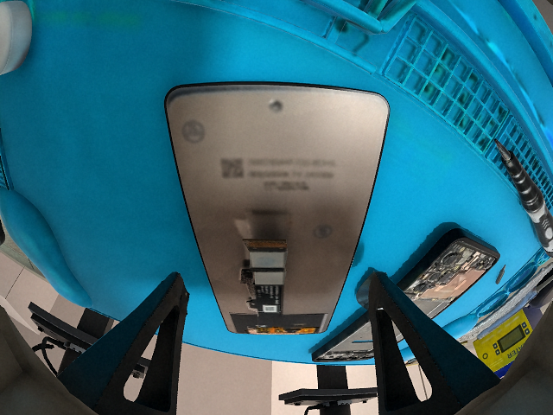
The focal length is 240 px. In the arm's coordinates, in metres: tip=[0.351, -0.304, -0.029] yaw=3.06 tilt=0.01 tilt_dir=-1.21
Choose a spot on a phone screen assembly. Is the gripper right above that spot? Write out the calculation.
Phone screen assembly: pixel (253, 142)
Spot straight below the gripper: (277, 269)
Offset right in the picture ≈ -0.008 m
Offset up in the picture ≈ 0.058 m
Picture right, in the arm's axes = (cos(yaw), sin(yaw)) = (cos(3.06), sin(3.06)) = (-0.997, 0.082)
Picture up, in the arm's axes = (-sin(yaw), cos(yaw)) = (-0.082, -0.997)
Move = offset right * picture right + offset up * picture up = -0.008 * (-0.997, 0.082) + 0.058 * (-0.082, -0.997) = (0.003, -0.058) m
New position = tip + move = (0.351, -0.304) + (0.003, -0.058) = (0.354, -0.362) m
Length of the move = sqrt(0.003^2 + (-0.058)^2) = 0.058 m
Lined up (within 0.02 m)? 0.058 >= 0.02, so no
